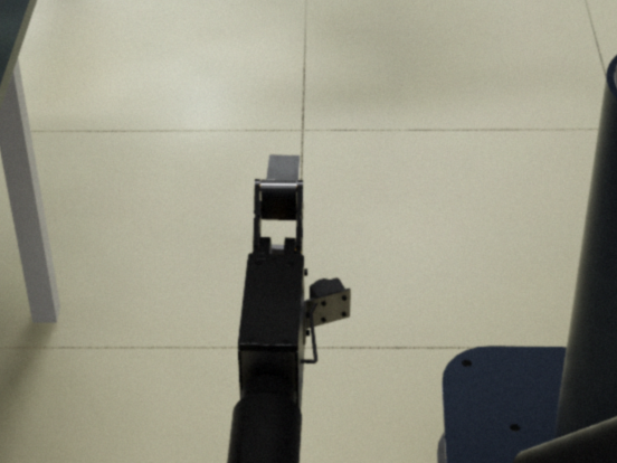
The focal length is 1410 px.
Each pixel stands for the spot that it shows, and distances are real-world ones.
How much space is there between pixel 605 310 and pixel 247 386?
1.897ft

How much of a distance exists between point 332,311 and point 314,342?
0.047 m

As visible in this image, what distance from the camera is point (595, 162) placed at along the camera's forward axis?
4.471 ft

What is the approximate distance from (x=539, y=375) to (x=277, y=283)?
0.907 meters

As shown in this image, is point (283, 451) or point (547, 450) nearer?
point (547, 450)

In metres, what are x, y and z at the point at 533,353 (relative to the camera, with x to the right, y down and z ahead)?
(0.294, 0.160, 1.841)

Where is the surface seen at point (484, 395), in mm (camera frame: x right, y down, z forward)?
(223, 207, 1785)

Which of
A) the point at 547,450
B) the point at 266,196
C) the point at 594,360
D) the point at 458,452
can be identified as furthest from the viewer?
the point at 458,452

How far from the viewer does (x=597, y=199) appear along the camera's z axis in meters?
1.365

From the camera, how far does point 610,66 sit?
132.3 cm

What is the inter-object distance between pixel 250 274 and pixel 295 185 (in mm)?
76

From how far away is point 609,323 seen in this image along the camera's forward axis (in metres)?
1.418

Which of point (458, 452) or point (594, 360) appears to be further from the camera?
point (458, 452)

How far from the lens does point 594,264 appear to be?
1403mm

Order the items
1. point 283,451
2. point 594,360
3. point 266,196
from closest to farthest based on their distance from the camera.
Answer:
point 283,451
point 266,196
point 594,360

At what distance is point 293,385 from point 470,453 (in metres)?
0.805

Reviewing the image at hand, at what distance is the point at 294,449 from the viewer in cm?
90.4

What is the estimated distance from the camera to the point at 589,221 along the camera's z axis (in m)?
1.396

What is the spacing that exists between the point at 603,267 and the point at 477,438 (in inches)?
16.20

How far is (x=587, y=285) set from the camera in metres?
1.429

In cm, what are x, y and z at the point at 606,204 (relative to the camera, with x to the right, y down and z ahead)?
(28.5, -2.6, 134.9)

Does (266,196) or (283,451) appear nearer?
(283,451)

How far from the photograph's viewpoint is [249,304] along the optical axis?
958mm
